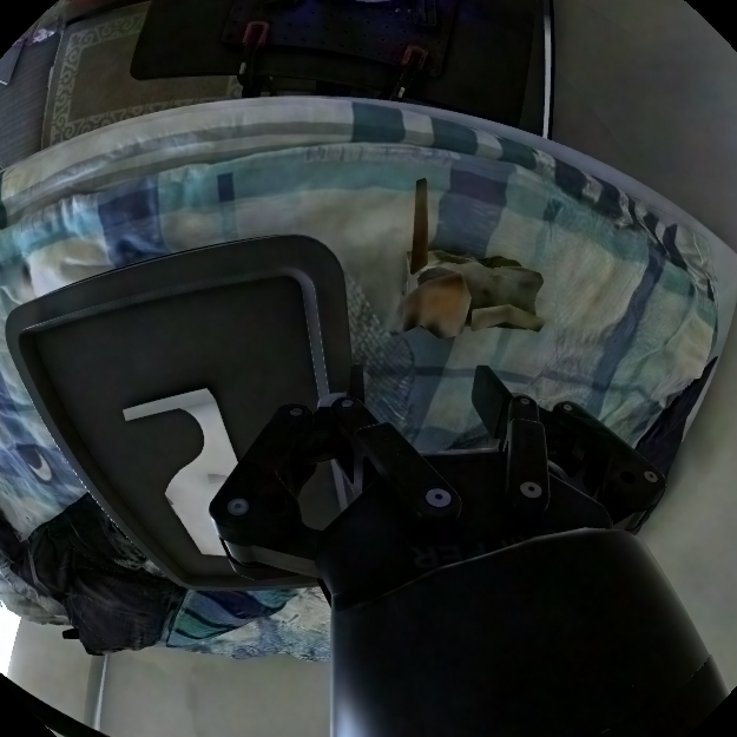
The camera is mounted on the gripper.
Is the separation between point 599,364 and the camera under 60 centimetres? True or false?
Answer: true
Which is farther out, the white card @ 188,501 or point 68,346?
Answer: white card @ 188,501
Does the gap between the lens and point 497,77 exceed 67 centimetres? True or false?
Answer: false
Please tell me the depth of point 627,190 as seen from the camera. [cm] A rough figure will do. Just the number.
Answer: 29
